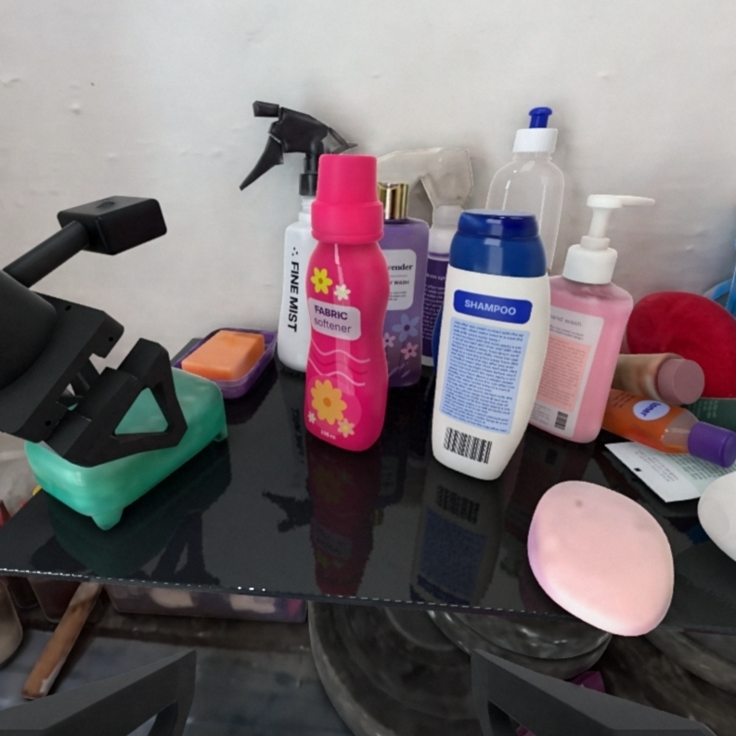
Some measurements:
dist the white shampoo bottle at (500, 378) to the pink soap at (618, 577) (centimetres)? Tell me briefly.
Around 10.9 cm, point to point.
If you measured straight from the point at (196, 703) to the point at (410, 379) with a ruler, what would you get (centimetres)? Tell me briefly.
Estimated: 37.6 cm.
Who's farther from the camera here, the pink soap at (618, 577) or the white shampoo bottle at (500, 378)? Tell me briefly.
It would be the white shampoo bottle.
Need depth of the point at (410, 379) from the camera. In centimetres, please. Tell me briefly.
Maybe 40.0 cm.
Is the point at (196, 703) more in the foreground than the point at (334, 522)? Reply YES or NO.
NO
